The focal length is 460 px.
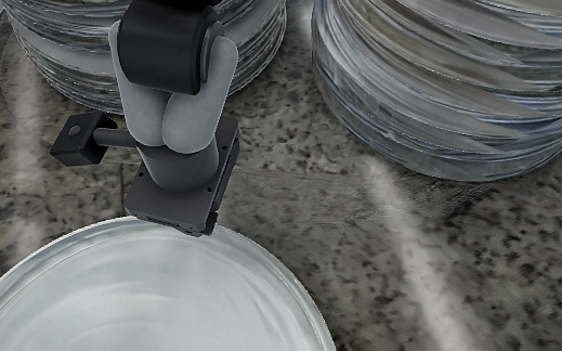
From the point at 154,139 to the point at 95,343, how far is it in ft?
0.712

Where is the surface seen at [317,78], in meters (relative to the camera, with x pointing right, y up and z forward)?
(0.047, 0.126, 0.597)

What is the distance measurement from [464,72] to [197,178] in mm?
258

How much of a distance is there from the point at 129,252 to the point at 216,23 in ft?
0.869

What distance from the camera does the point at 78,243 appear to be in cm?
45.4

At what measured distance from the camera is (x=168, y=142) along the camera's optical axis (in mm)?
312

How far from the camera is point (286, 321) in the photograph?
0.432m

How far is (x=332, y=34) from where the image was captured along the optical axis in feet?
1.677

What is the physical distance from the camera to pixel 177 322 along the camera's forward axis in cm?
42.5

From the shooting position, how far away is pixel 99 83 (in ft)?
1.732

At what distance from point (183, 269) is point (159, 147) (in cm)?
16.9

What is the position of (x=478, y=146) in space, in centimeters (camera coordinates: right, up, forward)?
(20.4, 3.0, 47.9)

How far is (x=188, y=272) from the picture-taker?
44.9 centimetres

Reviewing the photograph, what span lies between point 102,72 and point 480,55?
15.21 inches

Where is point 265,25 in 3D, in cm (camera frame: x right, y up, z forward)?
(-1.9, 18.8, 57.6)

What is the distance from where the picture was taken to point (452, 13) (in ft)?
1.242

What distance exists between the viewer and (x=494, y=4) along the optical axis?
353 millimetres
